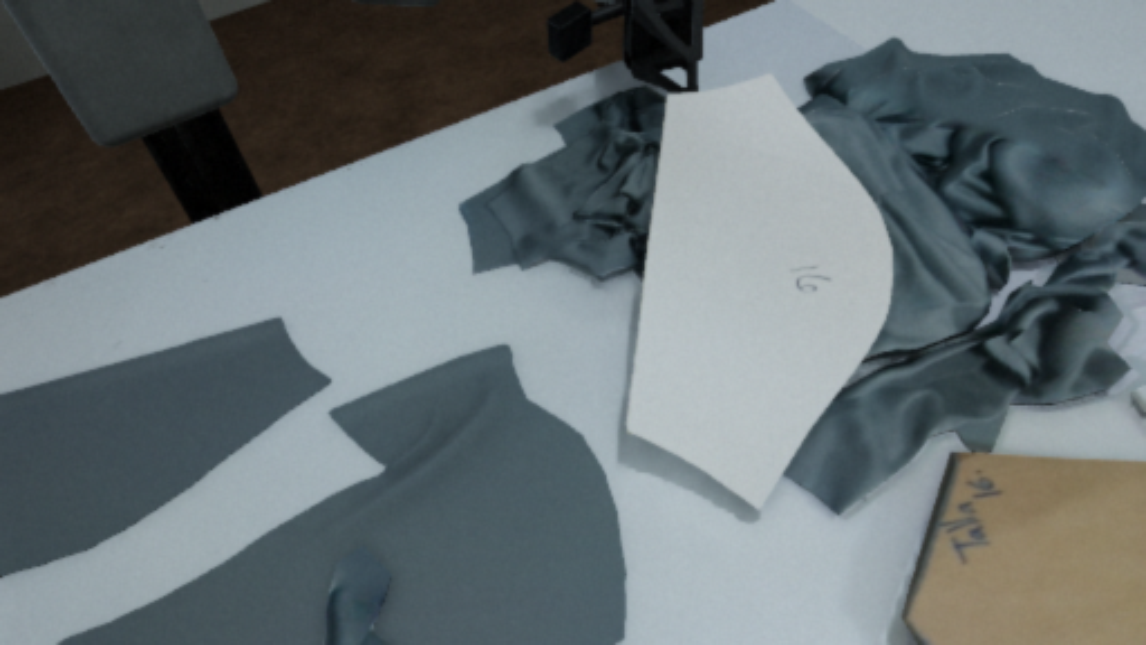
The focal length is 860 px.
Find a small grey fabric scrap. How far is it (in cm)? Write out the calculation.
Pixel: (341, 628)
Opposite edges: (329, 594), (387, 594)
Apparent size = 387 - 329 = 58 px
True size: about 3.9 cm
Distance = focal length * true size / apparent size = 860 * 3.9 / 58 = 57.8 cm
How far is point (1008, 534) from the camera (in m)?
0.522
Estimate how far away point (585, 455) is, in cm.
62.6
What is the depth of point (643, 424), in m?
0.592
